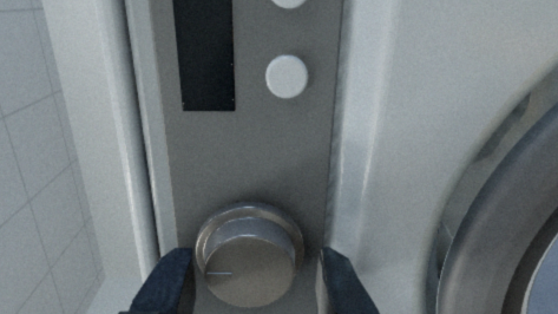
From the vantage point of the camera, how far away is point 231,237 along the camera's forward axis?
0.146 m

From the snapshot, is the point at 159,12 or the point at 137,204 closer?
the point at 159,12

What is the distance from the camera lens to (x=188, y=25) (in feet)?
0.424

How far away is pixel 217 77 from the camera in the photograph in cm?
13.7

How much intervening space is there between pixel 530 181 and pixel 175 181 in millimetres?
137

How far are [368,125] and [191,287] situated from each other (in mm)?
93

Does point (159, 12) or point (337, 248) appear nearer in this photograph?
point (159, 12)

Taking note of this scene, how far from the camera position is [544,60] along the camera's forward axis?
127 mm

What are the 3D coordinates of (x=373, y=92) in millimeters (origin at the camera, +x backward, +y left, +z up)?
(-131, -33, 23)

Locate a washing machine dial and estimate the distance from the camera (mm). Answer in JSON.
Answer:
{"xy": [232, 260], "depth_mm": 149}

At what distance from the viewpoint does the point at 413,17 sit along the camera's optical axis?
0.119m

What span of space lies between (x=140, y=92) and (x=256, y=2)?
0.184 ft

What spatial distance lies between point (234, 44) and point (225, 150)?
4.2 cm

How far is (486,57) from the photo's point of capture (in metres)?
0.125

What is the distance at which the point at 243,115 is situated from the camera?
0.473ft

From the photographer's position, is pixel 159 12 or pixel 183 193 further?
pixel 183 193

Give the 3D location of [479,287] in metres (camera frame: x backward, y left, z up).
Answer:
(-0.153, -0.083, -0.054)

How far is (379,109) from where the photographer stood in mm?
131
